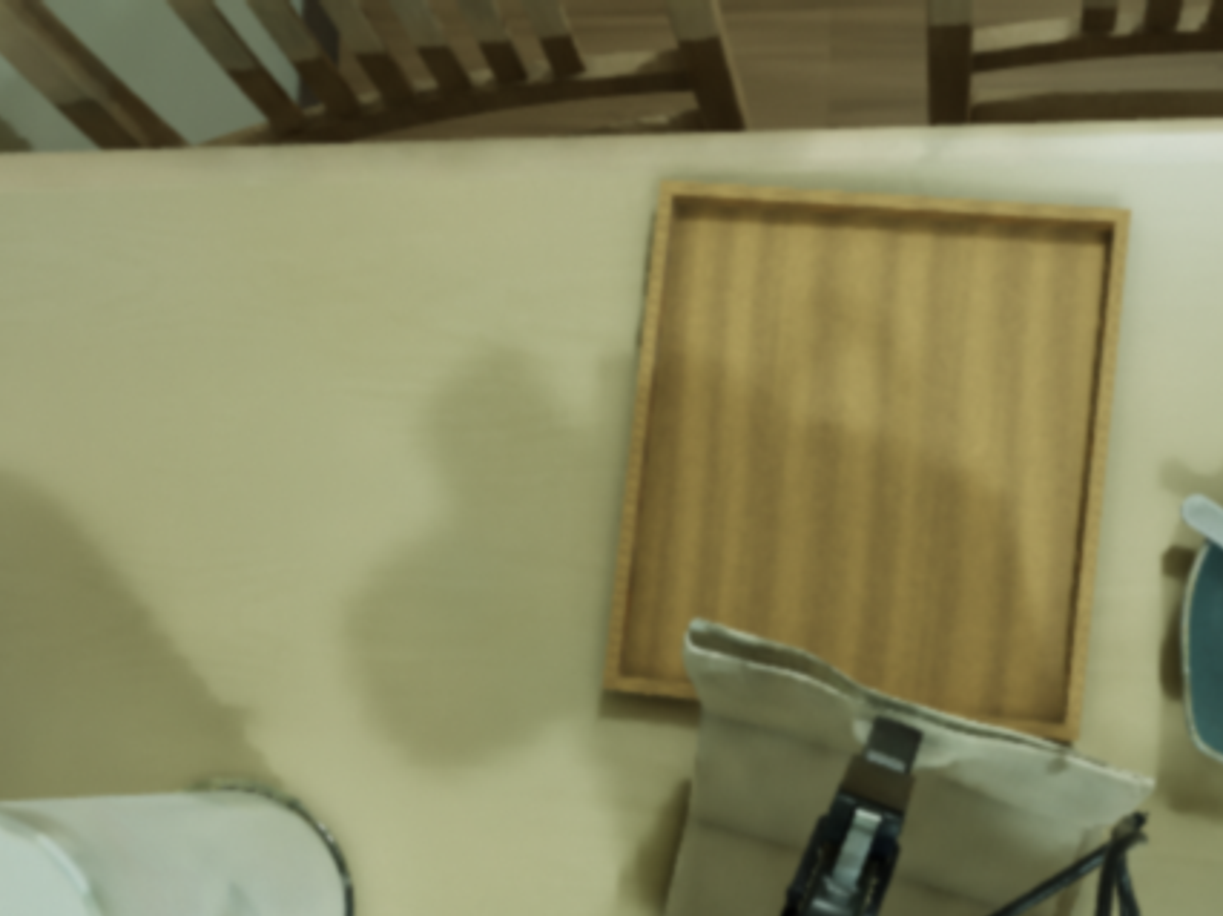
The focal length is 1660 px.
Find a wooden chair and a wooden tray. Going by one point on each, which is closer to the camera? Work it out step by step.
Wooden chair: pixel (337, 119), depth ≈ 129.0 cm
Wooden tray: pixel (661, 225), depth ≈ 97.4 cm
Comparison: 97.4 < 129.0
Answer: wooden tray
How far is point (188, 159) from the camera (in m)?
1.049
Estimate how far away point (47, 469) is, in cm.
104.8
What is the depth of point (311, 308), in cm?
102.9
